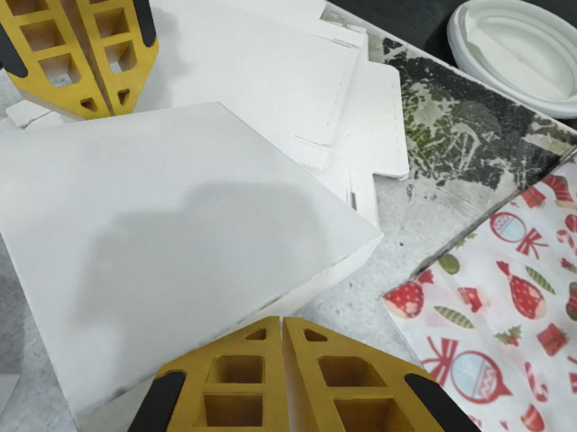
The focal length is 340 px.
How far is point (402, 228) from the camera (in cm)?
20.6
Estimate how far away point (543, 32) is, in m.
0.340
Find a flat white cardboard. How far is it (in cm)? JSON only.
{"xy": [367, 106], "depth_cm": 23.4}
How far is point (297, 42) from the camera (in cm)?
24.9
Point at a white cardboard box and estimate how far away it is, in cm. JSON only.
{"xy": [186, 260], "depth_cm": 9.3}
